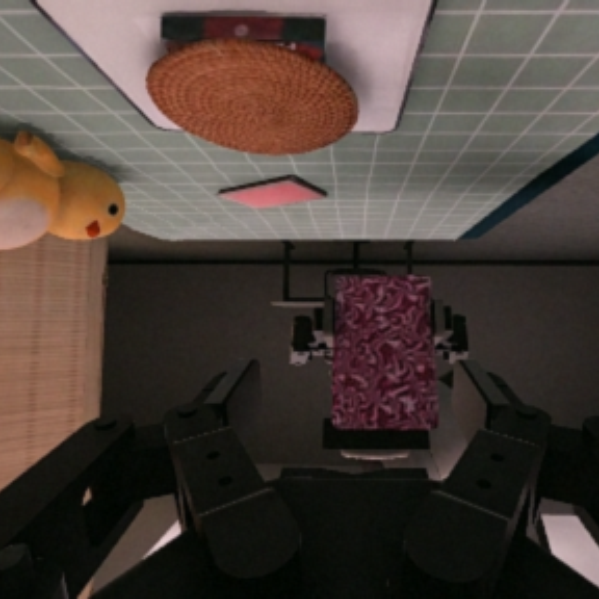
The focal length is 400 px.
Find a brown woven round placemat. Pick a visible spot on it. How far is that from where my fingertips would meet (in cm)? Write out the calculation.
Where the fingertips would meet: pixel (356, 382), depth ≈ 15.2 cm
Brown woven round placemat: pixel (194, 77), depth ≈ 25.5 cm
Forward = object depth − fingertip depth = 25.5 − 15.2 = 10.3 cm
Right of the fingertips ≈ -10.0 cm
Down from the fingertips ≈ -17.2 cm
Total distance = √(forward² + right² + down²) = √(10.3² + (-10.0)² + (-17.2)²) = 22.4 cm
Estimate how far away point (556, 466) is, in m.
0.098
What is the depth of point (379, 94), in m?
0.309
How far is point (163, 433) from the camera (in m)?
0.105
